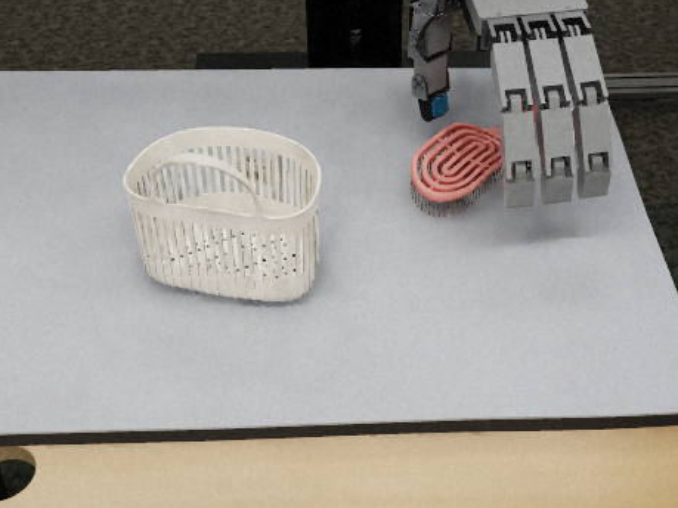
> Tell me the distance from the viewpoint to point [482, 470]. (Unit: centimetres)
81.0 cm
> what is distance of the white plastic basket seen at [191, 229] to the camera
(Unit: centimetres)
87.1 cm
> From the camera, how far is the pink hairbrush seen at [473, 149] (centimetres)?
102.4 cm
> Determine whether point [167, 474] is positioned farther from the camera than point [488, 121].
No
